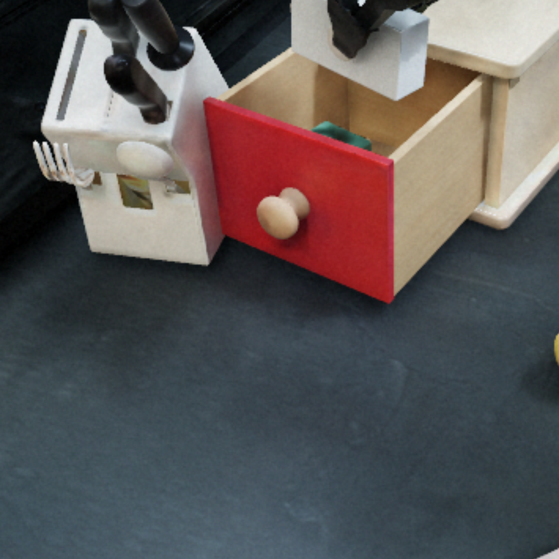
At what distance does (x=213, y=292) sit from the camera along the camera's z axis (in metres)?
0.55

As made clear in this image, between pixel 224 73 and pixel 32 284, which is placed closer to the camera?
pixel 32 284

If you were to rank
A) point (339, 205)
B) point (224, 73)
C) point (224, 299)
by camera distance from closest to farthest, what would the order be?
point (339, 205) < point (224, 299) < point (224, 73)

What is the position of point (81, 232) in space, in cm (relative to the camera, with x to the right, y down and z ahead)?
(-12.0, -2.9, 60.3)

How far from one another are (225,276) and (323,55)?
14.6 cm

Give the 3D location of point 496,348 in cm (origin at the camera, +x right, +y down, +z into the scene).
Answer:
(11.3, 3.6, 50.0)

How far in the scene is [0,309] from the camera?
554 millimetres

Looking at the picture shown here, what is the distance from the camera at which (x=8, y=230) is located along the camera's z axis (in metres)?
0.57

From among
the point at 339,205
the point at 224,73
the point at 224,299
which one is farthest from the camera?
the point at 224,73

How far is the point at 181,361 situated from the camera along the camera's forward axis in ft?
1.68

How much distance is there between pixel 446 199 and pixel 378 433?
5.69 inches

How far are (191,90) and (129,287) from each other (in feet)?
0.40

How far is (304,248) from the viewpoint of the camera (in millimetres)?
533

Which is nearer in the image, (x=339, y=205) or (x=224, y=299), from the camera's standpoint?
(x=339, y=205)

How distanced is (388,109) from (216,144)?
0.442 feet

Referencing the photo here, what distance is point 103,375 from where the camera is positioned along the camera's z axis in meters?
0.51

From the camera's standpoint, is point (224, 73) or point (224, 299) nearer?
point (224, 299)

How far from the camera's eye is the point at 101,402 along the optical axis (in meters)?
0.49

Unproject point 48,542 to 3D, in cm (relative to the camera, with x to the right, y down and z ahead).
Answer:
(-10.0, 11.4, 43.2)

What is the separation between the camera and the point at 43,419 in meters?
0.49

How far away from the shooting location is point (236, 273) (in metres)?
0.56

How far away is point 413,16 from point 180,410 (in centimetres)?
22.0

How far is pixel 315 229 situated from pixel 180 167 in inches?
3.06
